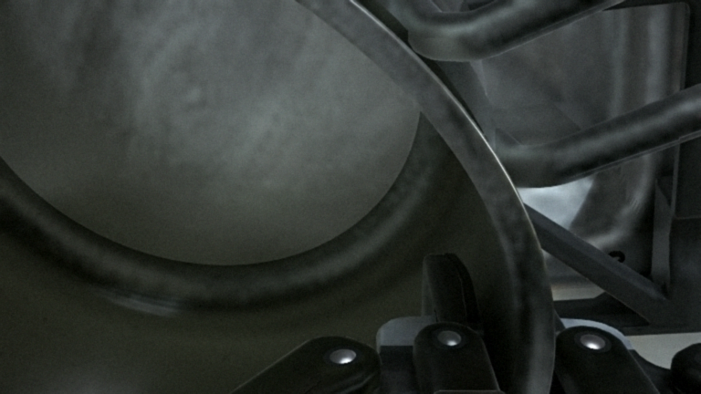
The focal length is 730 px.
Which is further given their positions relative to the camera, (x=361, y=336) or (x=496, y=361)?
(x=361, y=336)

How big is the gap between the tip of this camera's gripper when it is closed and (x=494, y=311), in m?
0.023

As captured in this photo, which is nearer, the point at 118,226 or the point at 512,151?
the point at 512,151

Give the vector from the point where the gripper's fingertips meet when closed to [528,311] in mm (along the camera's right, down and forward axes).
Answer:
(-1, -5, -59)

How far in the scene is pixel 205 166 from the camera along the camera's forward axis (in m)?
0.218

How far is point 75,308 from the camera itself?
232 mm

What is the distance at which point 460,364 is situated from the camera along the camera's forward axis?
11.5 cm

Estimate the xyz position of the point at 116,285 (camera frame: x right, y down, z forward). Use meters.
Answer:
(-0.077, 0.029, 0.243)

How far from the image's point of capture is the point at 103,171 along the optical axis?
0.222 metres

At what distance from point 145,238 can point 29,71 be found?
0.063m

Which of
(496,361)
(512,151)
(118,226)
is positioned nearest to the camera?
(512,151)

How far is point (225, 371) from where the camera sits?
0.738ft

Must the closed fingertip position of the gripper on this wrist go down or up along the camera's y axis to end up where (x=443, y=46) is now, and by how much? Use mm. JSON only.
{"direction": "up", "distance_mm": 42}

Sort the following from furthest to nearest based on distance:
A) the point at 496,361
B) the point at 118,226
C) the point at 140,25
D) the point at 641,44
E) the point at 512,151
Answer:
1. the point at 641,44
2. the point at 118,226
3. the point at 140,25
4. the point at 496,361
5. the point at 512,151

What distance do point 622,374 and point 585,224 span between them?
0.204m

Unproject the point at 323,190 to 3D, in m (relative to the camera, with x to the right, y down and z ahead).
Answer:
(-0.008, -0.002, 0.220)

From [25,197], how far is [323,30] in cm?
11.2

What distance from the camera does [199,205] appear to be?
22.7cm

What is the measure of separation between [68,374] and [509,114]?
0.200m

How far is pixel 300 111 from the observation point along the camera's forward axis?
0.670ft

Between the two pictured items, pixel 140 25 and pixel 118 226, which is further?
pixel 118 226

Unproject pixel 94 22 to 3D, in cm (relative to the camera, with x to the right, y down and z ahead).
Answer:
(-6.7, -4.6, 19.2)

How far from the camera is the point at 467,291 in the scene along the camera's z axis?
0.144 metres

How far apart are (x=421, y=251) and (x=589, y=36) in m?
0.130

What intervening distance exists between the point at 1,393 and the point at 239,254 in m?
0.079

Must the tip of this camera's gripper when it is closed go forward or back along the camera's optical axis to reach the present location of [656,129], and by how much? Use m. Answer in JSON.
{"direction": "back", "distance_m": 0.075}

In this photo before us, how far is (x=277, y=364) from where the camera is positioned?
11.4cm
